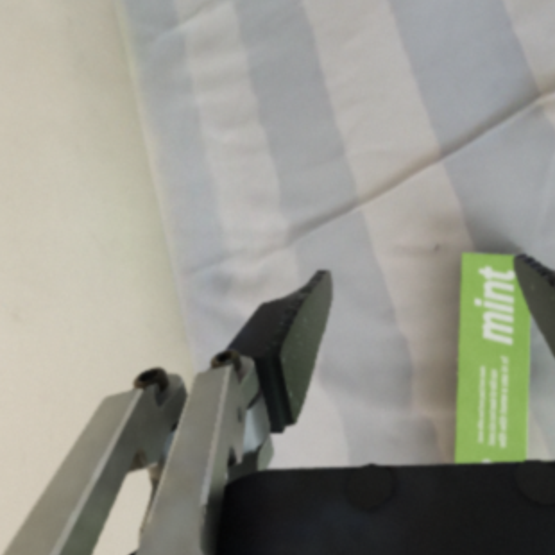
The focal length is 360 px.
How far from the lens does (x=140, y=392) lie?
7.0 centimetres

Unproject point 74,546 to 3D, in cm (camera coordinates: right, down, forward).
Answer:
(-1.7, 2.6, 5.0)

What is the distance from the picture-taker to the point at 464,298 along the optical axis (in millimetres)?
162

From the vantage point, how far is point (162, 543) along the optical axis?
4.4 centimetres

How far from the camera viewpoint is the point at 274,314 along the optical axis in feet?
0.336

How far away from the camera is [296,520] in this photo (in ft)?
0.154

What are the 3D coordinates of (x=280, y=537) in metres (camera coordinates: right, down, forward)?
(0.003, 0.027, 0.046)

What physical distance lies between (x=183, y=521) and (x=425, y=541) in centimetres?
2.5

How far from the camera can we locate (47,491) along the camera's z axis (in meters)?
0.056

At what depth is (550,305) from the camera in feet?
0.256

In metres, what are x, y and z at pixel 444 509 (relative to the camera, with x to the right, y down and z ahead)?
(0.021, 0.025, 0.041)

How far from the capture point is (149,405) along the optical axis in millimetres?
72

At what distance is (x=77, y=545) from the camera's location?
50 millimetres

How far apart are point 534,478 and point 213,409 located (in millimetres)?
43
